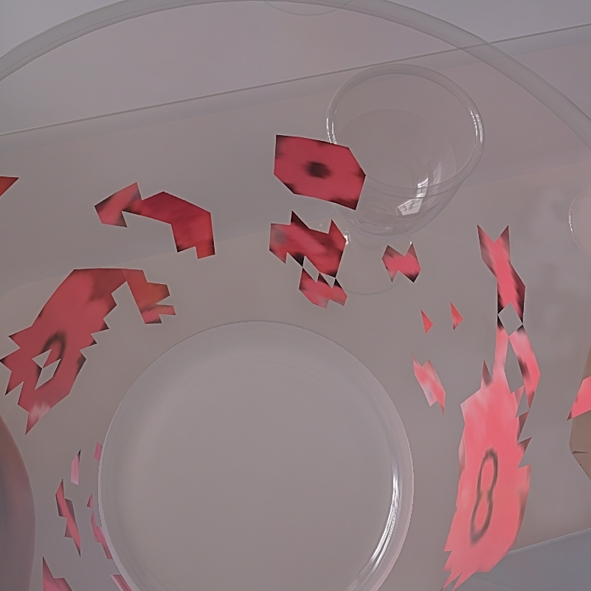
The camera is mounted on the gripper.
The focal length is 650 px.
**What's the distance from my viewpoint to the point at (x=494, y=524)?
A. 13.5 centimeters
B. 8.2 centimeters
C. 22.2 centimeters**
B

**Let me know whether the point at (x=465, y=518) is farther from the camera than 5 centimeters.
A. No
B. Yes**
B

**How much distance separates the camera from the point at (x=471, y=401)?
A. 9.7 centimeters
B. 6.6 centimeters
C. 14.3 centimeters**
A

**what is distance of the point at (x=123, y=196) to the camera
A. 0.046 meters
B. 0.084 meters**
B

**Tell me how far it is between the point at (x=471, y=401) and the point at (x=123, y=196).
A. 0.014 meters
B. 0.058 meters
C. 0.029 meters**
B

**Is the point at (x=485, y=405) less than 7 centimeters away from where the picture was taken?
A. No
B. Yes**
A

